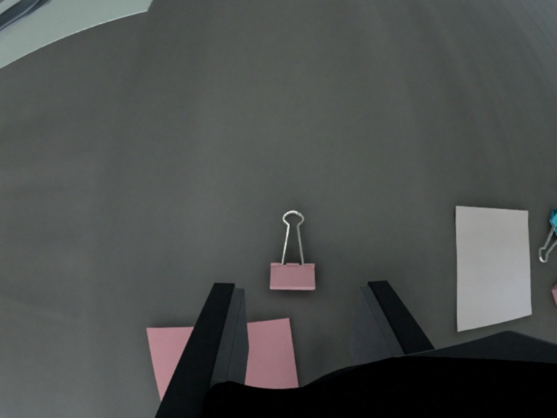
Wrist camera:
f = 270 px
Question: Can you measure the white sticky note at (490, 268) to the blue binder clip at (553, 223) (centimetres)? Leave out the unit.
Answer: 8.1

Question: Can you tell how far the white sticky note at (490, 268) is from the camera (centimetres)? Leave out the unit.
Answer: 12.8

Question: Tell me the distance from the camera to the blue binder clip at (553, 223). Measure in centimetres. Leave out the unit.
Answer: 13.0

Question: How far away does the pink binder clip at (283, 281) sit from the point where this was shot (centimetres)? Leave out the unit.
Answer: 12.1

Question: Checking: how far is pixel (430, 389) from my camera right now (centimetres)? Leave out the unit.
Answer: 1.4

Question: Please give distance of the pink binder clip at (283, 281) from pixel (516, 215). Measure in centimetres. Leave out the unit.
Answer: 16.1

